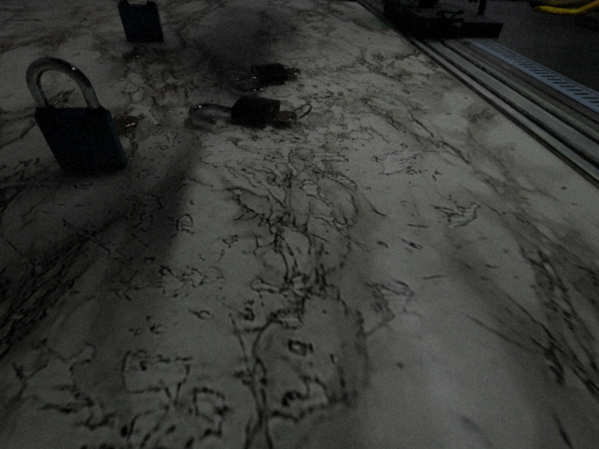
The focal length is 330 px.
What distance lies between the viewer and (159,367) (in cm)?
11.5

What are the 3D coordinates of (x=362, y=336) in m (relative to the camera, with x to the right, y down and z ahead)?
(0.024, 0.043, 0.127)

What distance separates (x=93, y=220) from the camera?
0.555ft

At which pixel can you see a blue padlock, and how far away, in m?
(89, 132), 0.182 m

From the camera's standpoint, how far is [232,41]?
0.437 metres

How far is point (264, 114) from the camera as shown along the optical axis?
246 mm

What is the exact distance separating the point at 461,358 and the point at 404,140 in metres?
0.171

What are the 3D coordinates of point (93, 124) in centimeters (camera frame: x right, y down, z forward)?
(-11.3, -5.5, 18.0)

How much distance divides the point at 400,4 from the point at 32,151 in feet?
1.854

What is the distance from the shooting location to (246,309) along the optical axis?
133 mm

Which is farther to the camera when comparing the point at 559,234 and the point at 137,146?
the point at 137,146

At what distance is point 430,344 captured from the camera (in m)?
0.125

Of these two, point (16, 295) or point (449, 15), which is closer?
point (16, 295)

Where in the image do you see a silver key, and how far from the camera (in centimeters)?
(281,115), 25.4 centimeters

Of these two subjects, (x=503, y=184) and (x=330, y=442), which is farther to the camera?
(x=503, y=184)

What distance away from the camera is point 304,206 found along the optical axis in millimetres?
184

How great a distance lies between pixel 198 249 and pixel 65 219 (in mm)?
74

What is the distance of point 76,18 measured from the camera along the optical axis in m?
0.496

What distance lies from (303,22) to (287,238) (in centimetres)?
50.8
